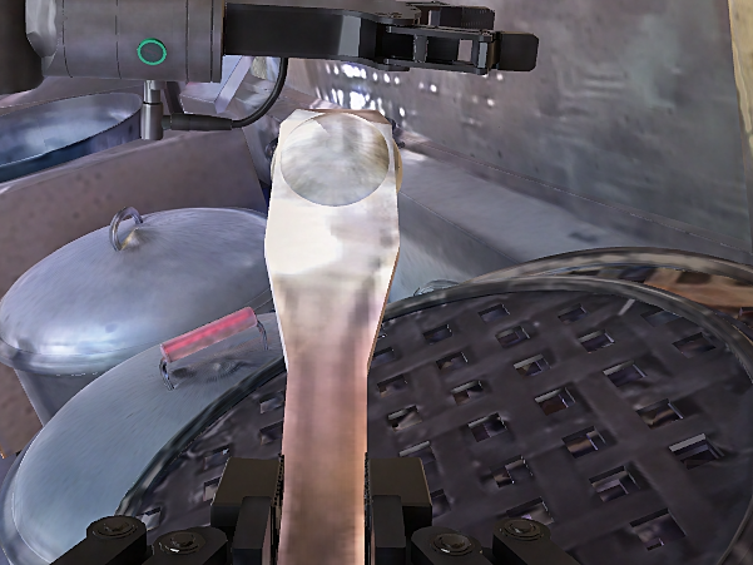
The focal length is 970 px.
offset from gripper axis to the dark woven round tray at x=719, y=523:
154 millimeters to the right, 120 millimeters down
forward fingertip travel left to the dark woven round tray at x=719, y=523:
223 millimeters
